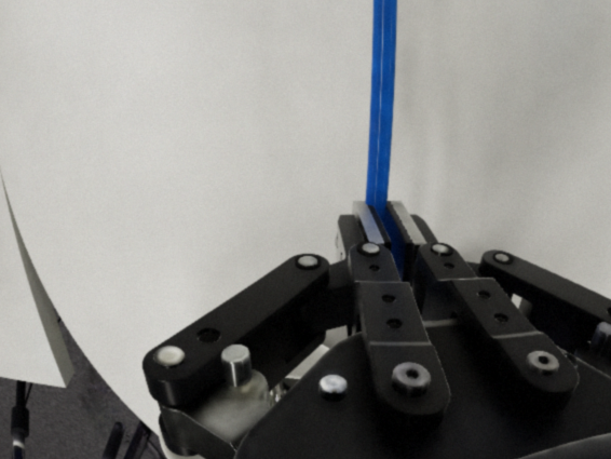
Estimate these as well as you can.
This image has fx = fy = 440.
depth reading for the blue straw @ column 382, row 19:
13.2 cm
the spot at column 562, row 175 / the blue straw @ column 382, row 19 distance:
22.1 cm
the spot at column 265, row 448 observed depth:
6.7 cm
